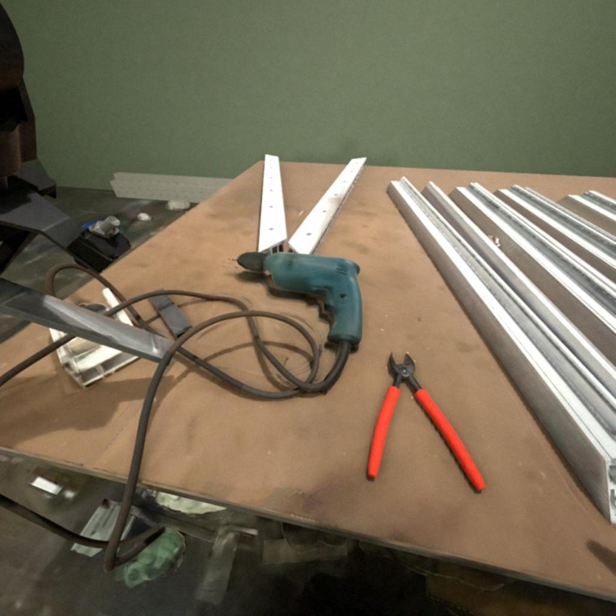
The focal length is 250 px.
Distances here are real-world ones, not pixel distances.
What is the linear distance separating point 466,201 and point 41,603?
152.6 cm

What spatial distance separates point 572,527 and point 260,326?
0.357 metres

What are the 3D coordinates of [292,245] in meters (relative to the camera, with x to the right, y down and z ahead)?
(-0.029, -0.120, 0.485)

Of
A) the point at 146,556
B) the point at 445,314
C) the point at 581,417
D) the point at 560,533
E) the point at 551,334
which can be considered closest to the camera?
the point at 560,533

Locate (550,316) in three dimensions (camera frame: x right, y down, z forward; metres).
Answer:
(0.304, 0.011, 0.320)

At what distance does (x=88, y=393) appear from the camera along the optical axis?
0.946ft

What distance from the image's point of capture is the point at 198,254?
522mm

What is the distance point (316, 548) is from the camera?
65.7 centimetres

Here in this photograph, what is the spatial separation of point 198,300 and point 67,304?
0.180 m

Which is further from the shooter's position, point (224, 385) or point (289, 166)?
point (289, 166)

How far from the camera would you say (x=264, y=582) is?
680 mm

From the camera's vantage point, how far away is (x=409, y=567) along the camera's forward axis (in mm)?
603

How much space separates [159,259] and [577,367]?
640 mm

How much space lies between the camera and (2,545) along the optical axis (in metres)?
0.732

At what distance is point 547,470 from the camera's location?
0.763ft

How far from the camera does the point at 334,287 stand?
0.376 metres

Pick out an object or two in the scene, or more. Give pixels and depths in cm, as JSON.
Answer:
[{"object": "grey metal strip", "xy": [165, 303], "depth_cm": 39.1}, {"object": "red handled pliers", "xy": [408, 363], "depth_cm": 31.1}, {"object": "long white profile", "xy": [590, 411], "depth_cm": 23.9}, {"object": "power cable", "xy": [145, 413], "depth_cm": 23.5}, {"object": "teal electric drill", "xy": [335, 294], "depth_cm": 36.7}]
